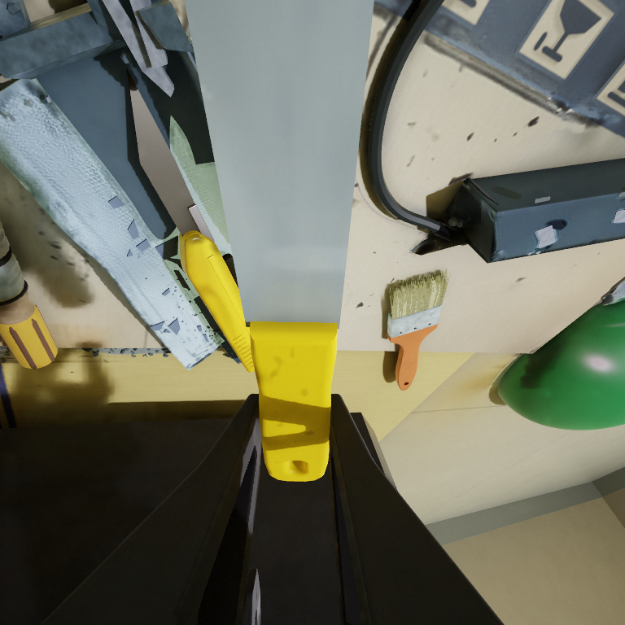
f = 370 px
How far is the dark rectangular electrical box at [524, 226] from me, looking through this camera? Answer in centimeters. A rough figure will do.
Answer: The camera is 26 cm from the dark rectangular electrical box at [524, 226].
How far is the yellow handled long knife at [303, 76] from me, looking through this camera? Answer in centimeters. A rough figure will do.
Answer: The camera is 4 cm from the yellow handled long knife at [303, 76].
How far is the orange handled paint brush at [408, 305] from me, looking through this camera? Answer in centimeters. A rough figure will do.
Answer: The camera is 35 cm from the orange handled paint brush at [408, 305].
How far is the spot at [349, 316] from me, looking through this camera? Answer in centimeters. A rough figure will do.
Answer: The camera is 36 cm from the spot at [349, 316].
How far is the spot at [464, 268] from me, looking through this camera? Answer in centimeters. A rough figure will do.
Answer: The camera is 35 cm from the spot at [464, 268].
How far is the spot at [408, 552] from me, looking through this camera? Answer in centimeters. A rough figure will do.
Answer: The camera is 6 cm from the spot at [408, 552].
